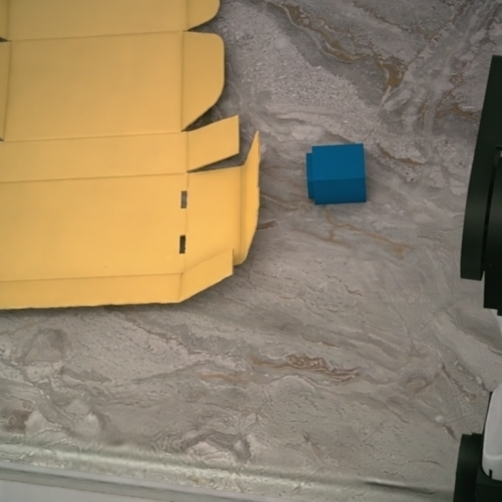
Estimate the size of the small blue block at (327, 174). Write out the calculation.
Physical span ≈ 4.3 cm
Edge pixels: (306, 176), (365, 172)
Apparent span = √((365 - 306)² + (176 - 172)²) = 59 px
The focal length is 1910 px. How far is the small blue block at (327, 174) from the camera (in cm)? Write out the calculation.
Depth = focal length × physical span / apparent span = 1910 × 4.3 / 59 = 139.2 cm
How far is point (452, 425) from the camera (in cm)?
131.1
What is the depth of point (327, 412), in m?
1.324
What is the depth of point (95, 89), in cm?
150.0
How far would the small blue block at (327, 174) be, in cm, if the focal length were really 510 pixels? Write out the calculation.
Depth = focal length × physical span / apparent span = 510 × 4.3 / 59 = 37.2 cm
